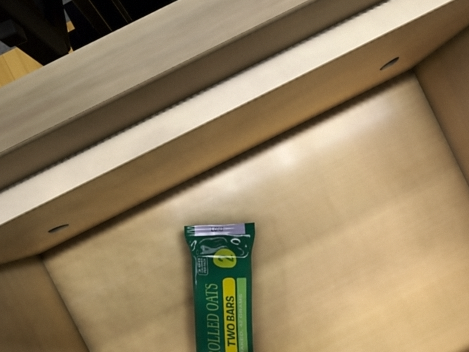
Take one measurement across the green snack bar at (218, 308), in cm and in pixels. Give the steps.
True size ≈ 4.3 cm
Endpoints: (193, 309), (252, 307)
Apparent size = √((252 - 193)² + (309 - 307)²) = 59 px
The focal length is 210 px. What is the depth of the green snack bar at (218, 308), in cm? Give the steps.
Depth = focal length × true size / apparent size = 210 × 4.3 / 59 = 15.3 cm
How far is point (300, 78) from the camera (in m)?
0.09
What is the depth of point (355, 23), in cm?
8.4
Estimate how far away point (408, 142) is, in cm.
17.6
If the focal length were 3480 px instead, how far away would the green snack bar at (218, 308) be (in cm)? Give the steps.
Depth = focal length × true size / apparent size = 3480 × 4.3 / 59 = 253.6 cm
